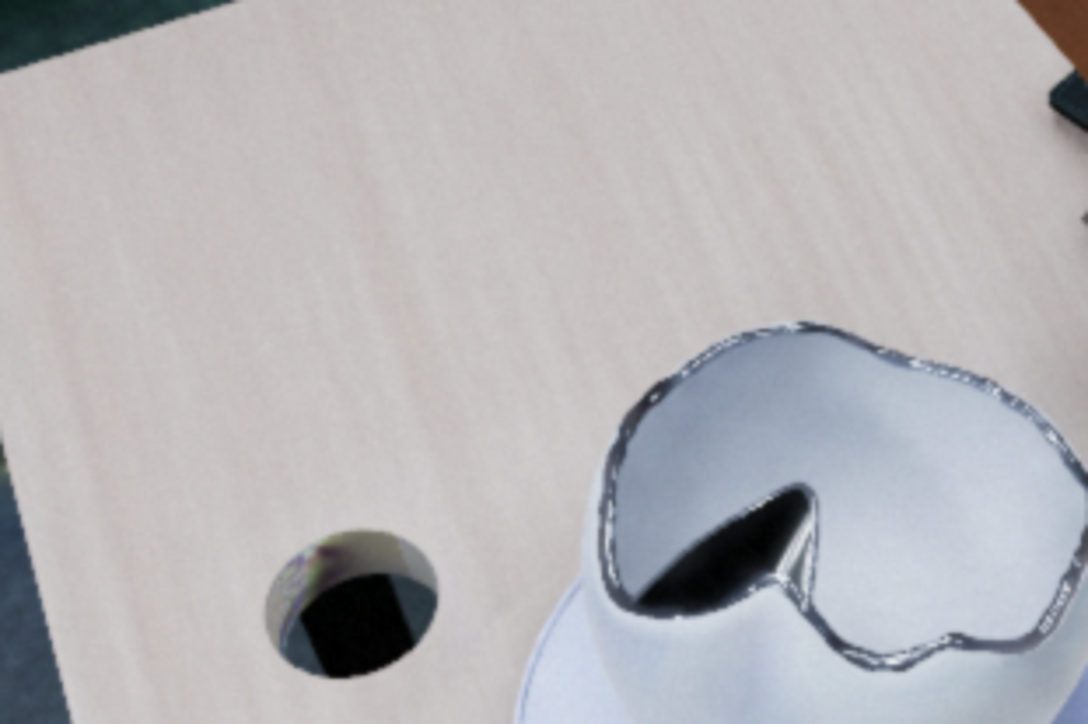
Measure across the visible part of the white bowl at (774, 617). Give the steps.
Actual size ≈ 13.0 cm
Opposite edges: (588, 503), (1083, 668)
Size in pixels = sqrt((1083 - 588)^2 + (668 - 503)^2) = 522 px
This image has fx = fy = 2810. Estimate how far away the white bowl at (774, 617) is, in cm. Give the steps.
Depth = focal length * actual size / size in pixels = 2810 * 13.0 / 522 = 70.0 cm
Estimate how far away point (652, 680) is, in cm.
68.3
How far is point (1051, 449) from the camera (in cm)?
74.5
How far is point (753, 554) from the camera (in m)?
0.669
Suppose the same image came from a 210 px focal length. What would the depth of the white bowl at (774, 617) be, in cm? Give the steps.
Depth = focal length * actual size / size in pixels = 210 * 13.0 / 522 = 5.2 cm
